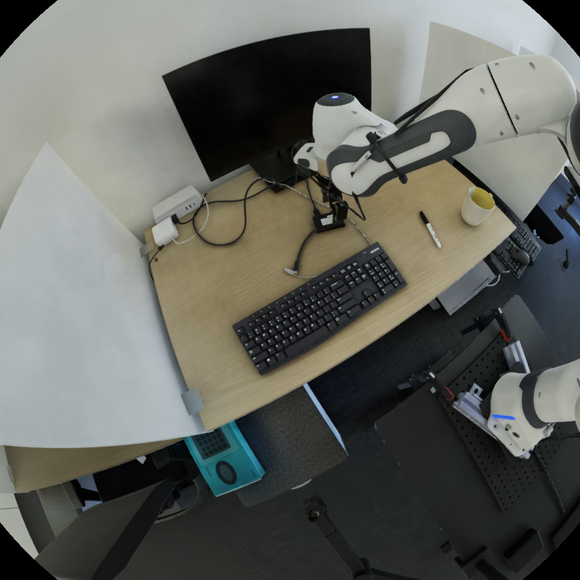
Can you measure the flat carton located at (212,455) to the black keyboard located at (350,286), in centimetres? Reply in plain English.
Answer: In the real scene, the flat carton located at (212,455) and the black keyboard located at (350,286) are separated by 62.9 centimetres, point to point.
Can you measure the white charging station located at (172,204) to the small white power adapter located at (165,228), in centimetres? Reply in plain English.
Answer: In the real scene, the white charging station located at (172,204) and the small white power adapter located at (165,228) are separated by 9.4 centimetres, point to point.
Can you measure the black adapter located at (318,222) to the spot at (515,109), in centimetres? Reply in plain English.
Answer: In the real scene, the black adapter located at (318,222) and the spot at (515,109) are separated by 58.9 centimetres, point to point.
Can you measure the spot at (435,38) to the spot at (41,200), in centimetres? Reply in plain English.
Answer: In the real scene, the spot at (435,38) and the spot at (41,200) are separated by 141.9 centimetres, point to point.
